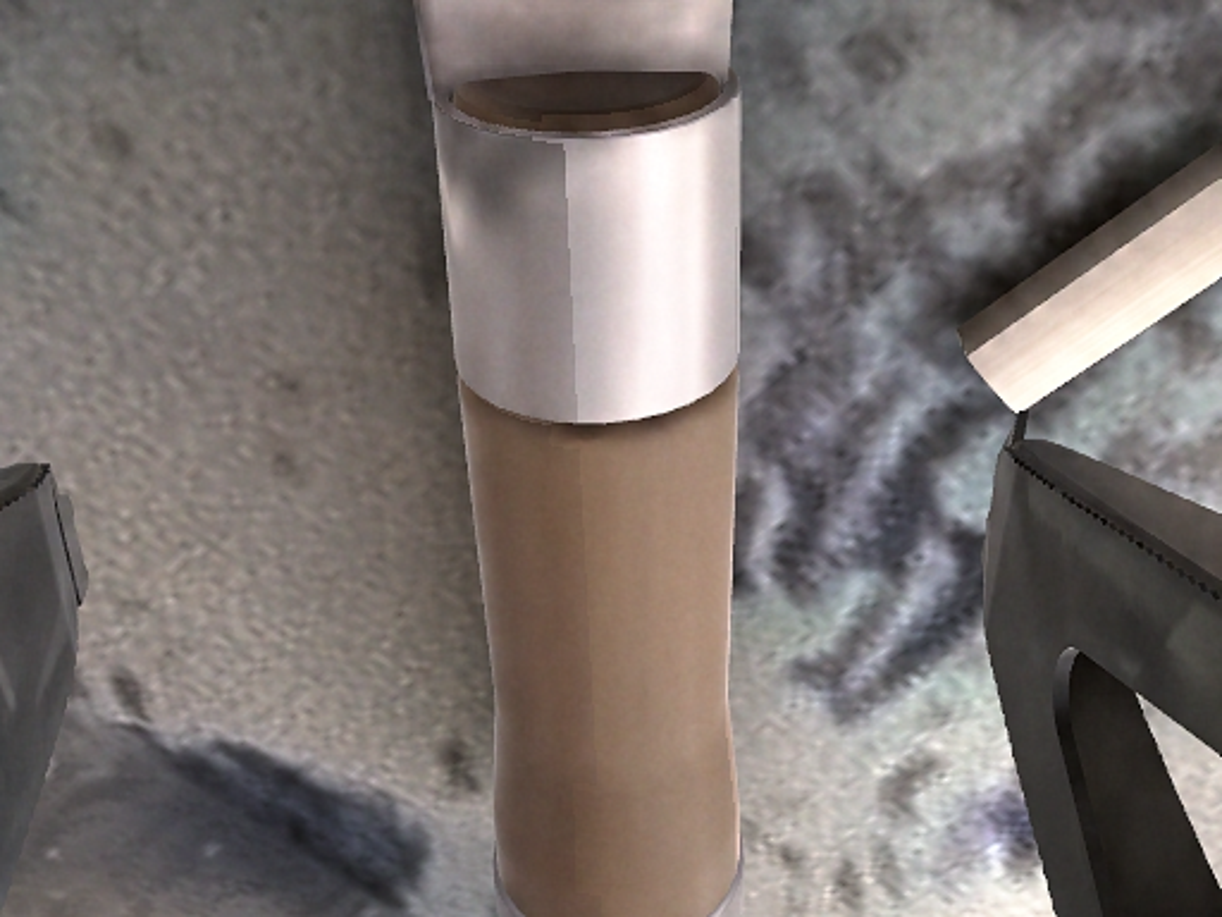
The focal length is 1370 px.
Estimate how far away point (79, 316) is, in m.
0.175
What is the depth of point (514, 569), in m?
0.158
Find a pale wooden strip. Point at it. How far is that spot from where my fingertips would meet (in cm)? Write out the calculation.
Where the fingertips would meet: pixel (533, 517), depth ≈ 11.0 cm
Pale wooden strip: pixel (1185, 235), depth ≈ 15.8 cm
Forward = object depth - fingertip depth = 15.8 - 11.0 = 4.8 cm
Right of the fingertips ≈ 7.3 cm
Down from the fingertips ≈ -3.1 cm
Distance = √(forward² + right² + down²) = √(4.8² + 7.3² + (-3.1)²) = 9.3 cm
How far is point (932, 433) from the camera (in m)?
0.182
